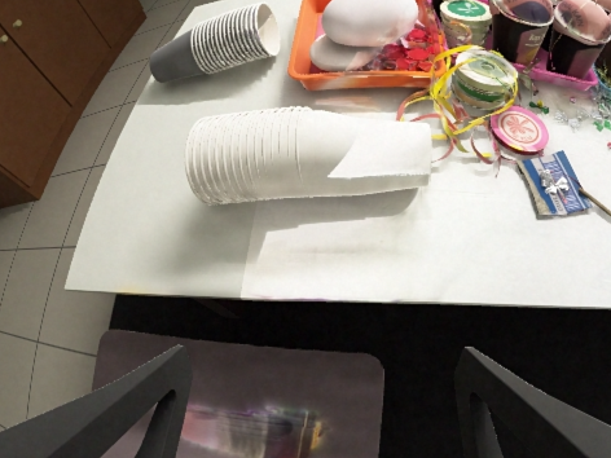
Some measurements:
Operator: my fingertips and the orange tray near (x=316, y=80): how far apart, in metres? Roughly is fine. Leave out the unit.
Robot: 0.35
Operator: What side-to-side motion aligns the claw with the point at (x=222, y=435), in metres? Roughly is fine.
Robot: left 0.14
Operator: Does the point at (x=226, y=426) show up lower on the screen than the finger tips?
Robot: yes
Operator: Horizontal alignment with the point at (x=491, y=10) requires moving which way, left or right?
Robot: right
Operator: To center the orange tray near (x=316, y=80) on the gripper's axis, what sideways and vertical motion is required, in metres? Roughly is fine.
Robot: left 0.02, up 0.09
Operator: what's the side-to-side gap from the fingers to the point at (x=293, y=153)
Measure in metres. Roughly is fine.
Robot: left 0.03
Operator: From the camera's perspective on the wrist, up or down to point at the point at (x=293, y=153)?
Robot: up
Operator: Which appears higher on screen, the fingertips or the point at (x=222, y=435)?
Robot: the fingertips
